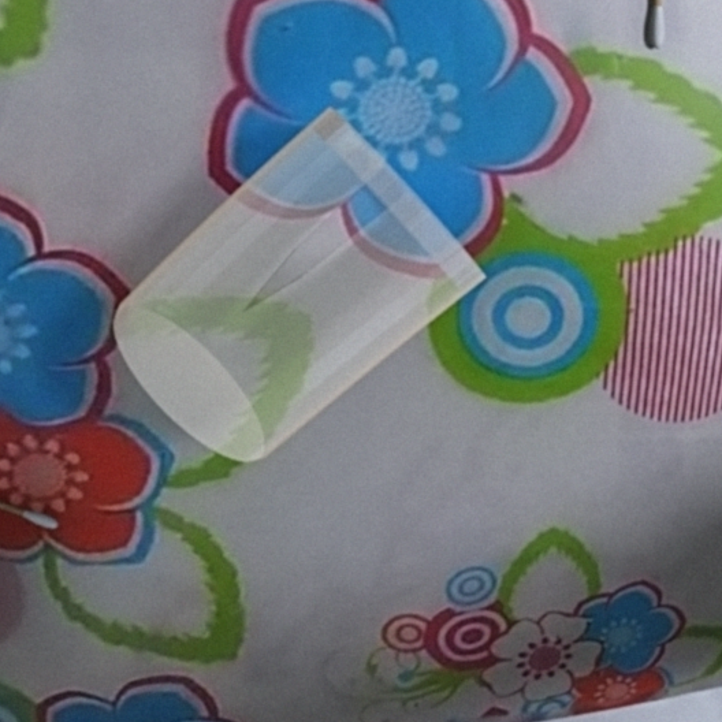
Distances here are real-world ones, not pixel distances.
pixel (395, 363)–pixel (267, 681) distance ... 129 mm
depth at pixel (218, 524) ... 241 mm
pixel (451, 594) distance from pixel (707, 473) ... 97 mm
